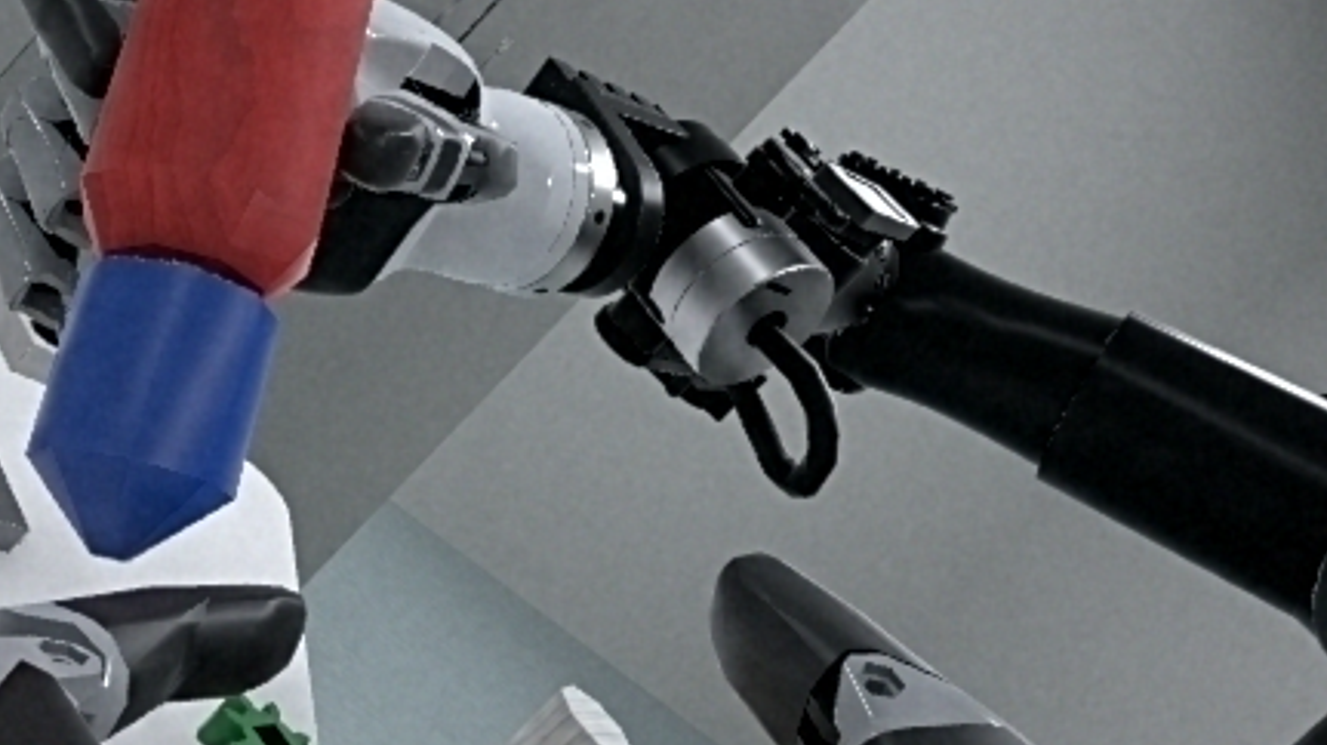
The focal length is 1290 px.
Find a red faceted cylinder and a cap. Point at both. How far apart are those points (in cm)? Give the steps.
Red faceted cylinder: pixel (207, 66), depth ≈ 19.3 cm
Cap: pixel (173, 386), depth ≈ 18.0 cm
Difference across the image ≈ 4.8 cm
Depth difference = 19.3 - 18.0 = 1.3 cm
Total distance = √(difference across the image² + depth difference²) = √(4.8² + 1.3²) = 5.0 cm
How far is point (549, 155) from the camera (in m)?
0.343
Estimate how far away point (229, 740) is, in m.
0.430
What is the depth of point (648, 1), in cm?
202.0
